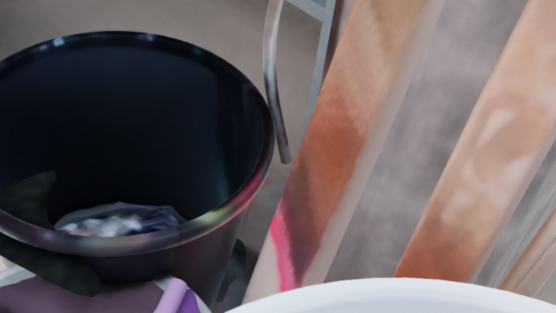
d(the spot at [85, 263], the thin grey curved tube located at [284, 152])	28.7 cm
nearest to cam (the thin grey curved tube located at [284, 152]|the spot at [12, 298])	the spot at [12, 298]
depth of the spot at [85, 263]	65.6 cm
